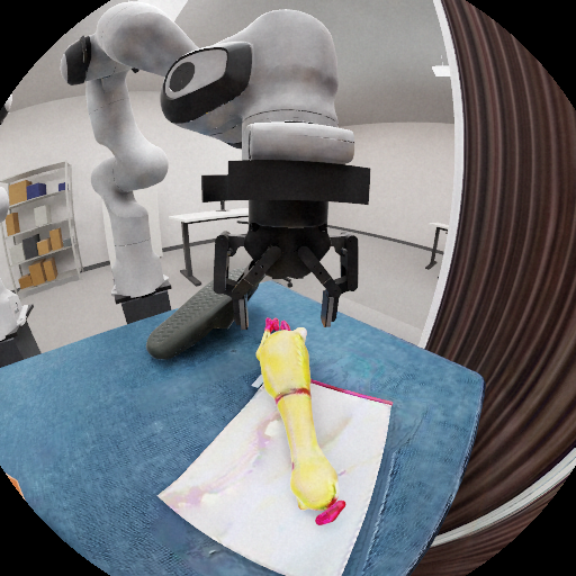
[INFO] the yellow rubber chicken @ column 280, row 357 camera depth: 10.9 inches.
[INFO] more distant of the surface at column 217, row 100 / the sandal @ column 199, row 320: The sandal @ column 199, row 320.
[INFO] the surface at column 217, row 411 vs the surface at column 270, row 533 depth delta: 5.5 inches.
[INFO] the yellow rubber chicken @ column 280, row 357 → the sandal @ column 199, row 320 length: 6.2 inches.
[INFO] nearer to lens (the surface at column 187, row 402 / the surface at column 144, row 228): The surface at column 187, row 402.
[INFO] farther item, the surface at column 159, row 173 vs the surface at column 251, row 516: The surface at column 159, row 173.
